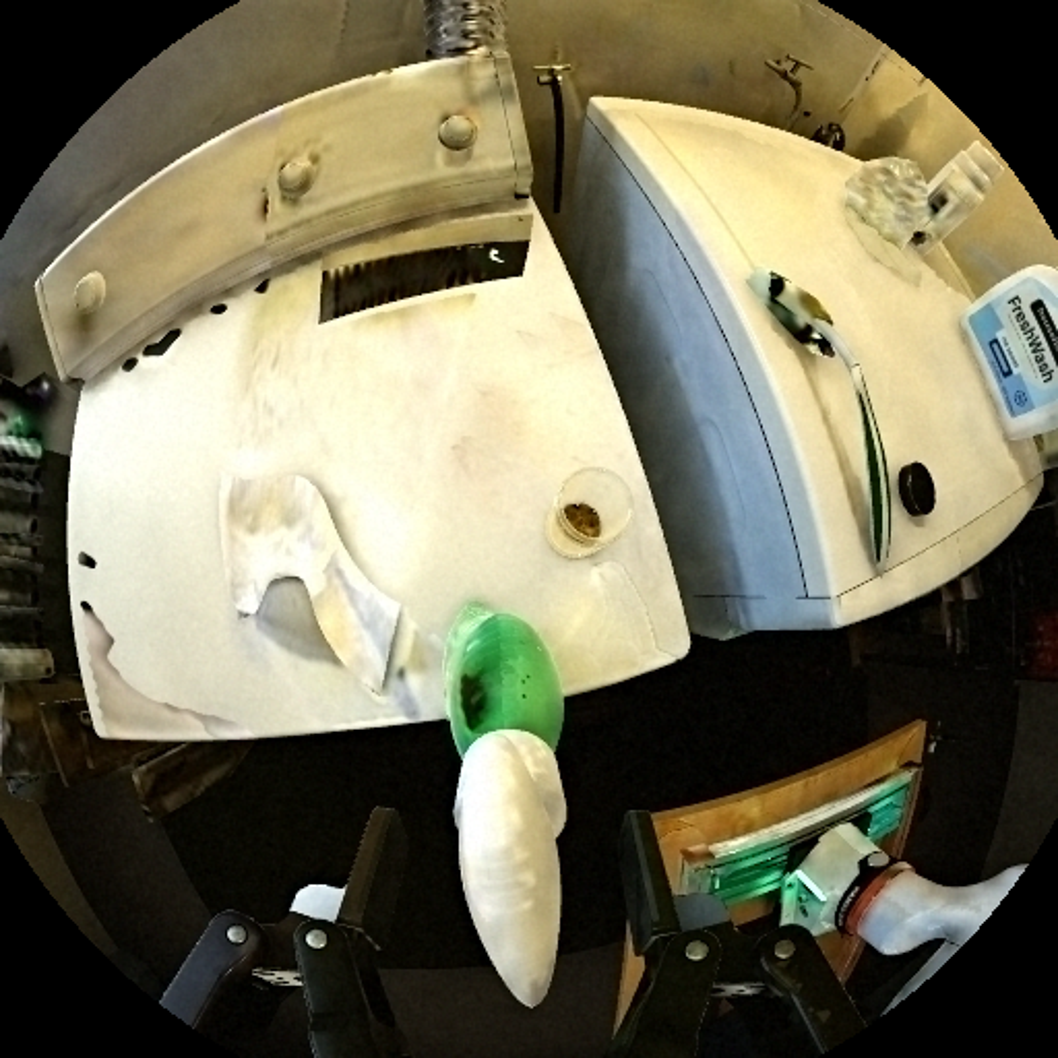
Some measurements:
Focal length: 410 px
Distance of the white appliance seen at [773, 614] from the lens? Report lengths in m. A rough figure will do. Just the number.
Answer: 0.34
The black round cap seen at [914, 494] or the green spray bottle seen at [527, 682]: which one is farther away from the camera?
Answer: black round cap
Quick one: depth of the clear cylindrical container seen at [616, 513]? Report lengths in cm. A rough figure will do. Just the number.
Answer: 27
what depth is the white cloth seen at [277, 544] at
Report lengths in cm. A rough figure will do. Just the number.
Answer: 30
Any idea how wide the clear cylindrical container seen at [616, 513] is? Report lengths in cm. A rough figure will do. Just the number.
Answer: 5
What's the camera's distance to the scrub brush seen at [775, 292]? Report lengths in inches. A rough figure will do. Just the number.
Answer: 10
